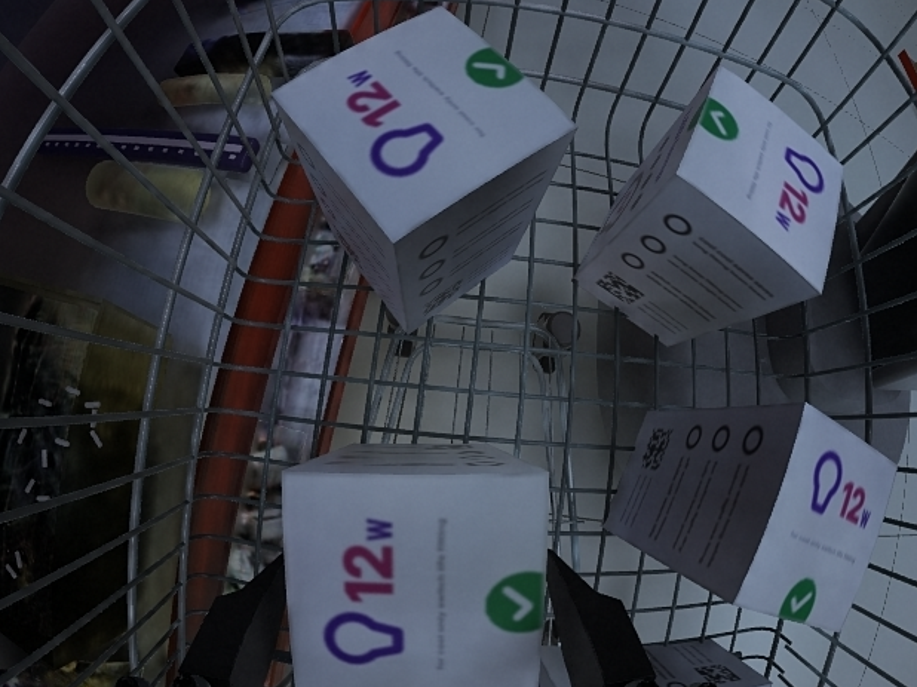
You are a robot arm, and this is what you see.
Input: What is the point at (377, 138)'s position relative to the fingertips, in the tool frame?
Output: 0.011 metres to the left, 0.123 metres up, 0.008 metres forward
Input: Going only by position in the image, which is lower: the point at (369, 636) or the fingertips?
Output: the point at (369, 636)
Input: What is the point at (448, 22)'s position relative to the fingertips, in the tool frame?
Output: 0.010 metres to the right, 0.168 metres up, 0.028 metres forward
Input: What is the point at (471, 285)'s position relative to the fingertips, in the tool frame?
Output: 0.024 metres to the right, 0.071 metres up, 0.104 metres forward
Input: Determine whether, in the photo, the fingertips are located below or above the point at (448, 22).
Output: below
